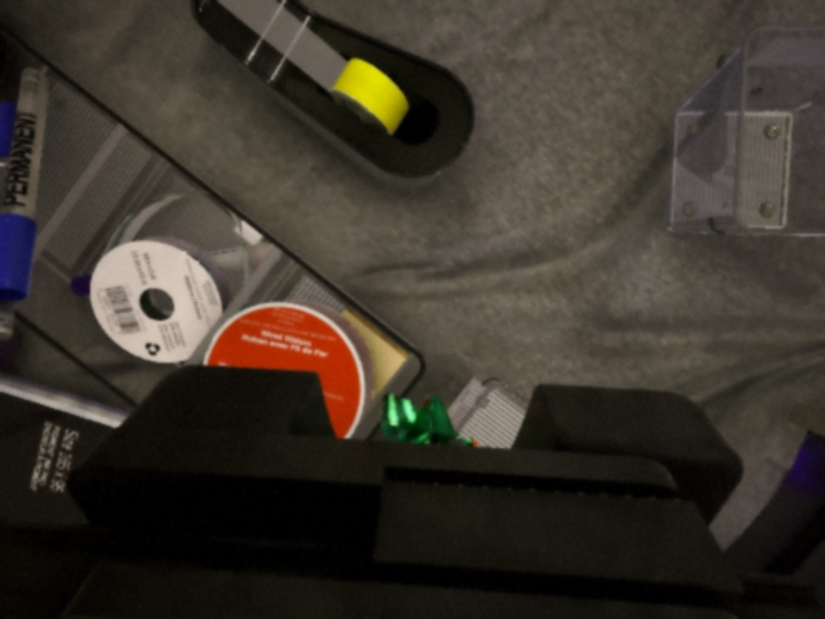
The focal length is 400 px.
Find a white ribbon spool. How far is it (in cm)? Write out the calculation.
Pixel: (140, 329)
Opposite edges: (140, 205), (175, 362)
Size in pixels = √((175 - 140)² + (362 - 205)²) = 161 px
Physical size ≈ 10.8 cm
Distance from the camera = focal length × physical size / size in pixels = 400 × 10.8 / 161 = 26.8 cm
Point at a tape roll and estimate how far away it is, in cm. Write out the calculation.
Pixel: (369, 92)
Opposite edges: (340, 77), (402, 118)
Size in pixels = √((402 - 340)² + (118 - 77)²) = 74 px
Physical size ≈ 3.9 cm
Distance from the camera = focal length × physical size / size in pixels = 400 × 3.9 / 74 = 21.1 cm
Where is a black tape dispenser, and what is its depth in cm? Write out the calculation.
Pixel: (426, 134)
Opposite edges: (297, 115), (360, 32)
Size in pixels = √((360 - 297)² + (115 - 32)²) = 104 px
Physical size ≈ 6.1 cm
Distance from the camera = focal length × physical size / size in pixels = 400 × 6.1 / 104 = 23.5 cm
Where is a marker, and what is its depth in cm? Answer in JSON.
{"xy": [20, 176], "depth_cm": 23.6}
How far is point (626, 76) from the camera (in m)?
0.271
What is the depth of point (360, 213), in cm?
27.9
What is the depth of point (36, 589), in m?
0.035
